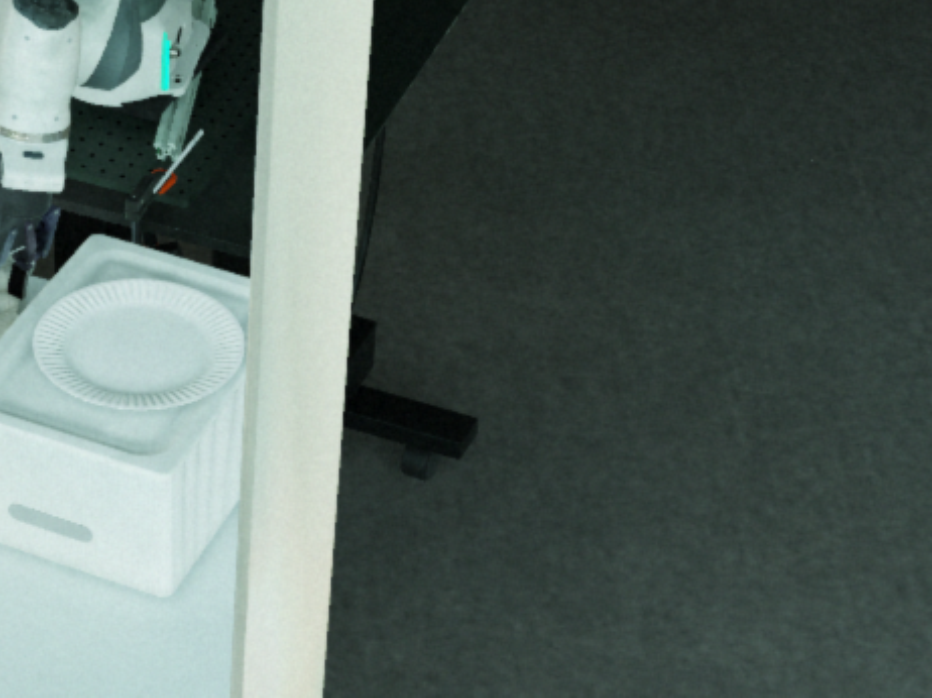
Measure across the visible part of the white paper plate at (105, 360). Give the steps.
Actual span ≈ 22.9 cm
Edges: (32, 343), (244, 343)
Span in the image = 244 - 32 = 212 px
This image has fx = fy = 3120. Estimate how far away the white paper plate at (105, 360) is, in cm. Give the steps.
Depth = focal length * actual span / span in the image = 3120 * 22.9 / 212 = 337.0 cm
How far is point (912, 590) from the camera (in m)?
4.49
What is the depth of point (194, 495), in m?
3.29
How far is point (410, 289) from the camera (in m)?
5.01
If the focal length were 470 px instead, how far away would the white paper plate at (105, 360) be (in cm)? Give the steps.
Depth = focal length * actual span / span in the image = 470 * 22.9 / 212 = 50.8 cm
